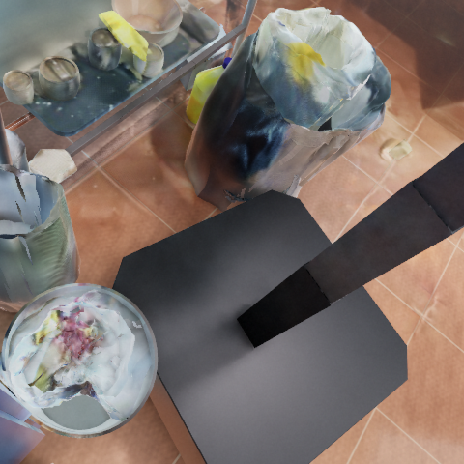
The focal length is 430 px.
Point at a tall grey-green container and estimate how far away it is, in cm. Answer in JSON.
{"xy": [24, 237], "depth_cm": 74.5}
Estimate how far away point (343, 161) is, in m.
1.711
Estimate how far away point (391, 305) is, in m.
1.464
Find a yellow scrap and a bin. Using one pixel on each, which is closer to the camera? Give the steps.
Yellow scrap: pixel (129, 41), depth ≈ 111.2 cm
Bin: pixel (67, 359), depth ≈ 84.8 cm
Depths: 84.8 < 111.2
Closer: bin
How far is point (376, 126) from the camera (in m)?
1.174
